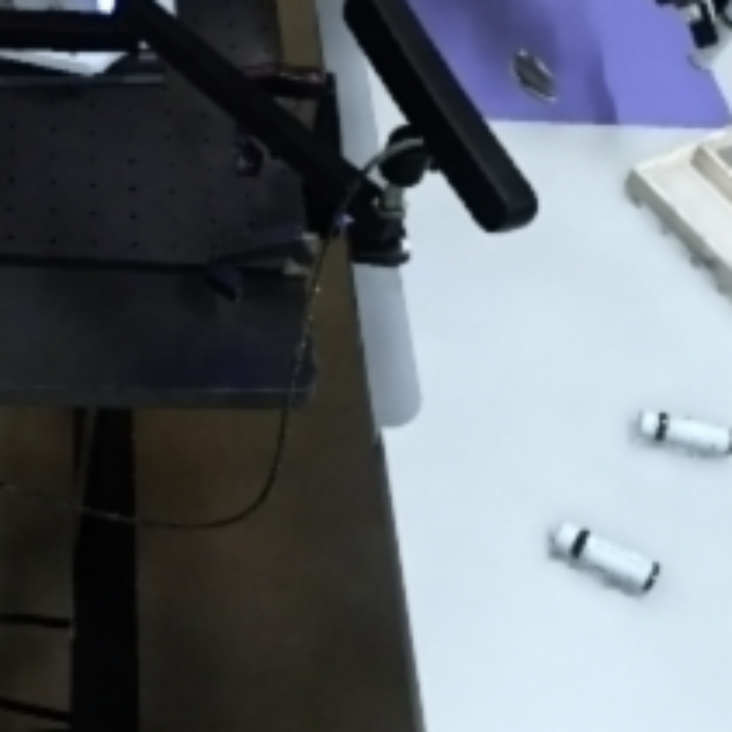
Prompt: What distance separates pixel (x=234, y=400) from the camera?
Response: 117.5 centimeters

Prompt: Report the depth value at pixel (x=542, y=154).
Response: 145.1 centimeters

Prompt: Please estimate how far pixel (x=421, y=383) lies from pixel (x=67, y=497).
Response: 84.1 centimeters

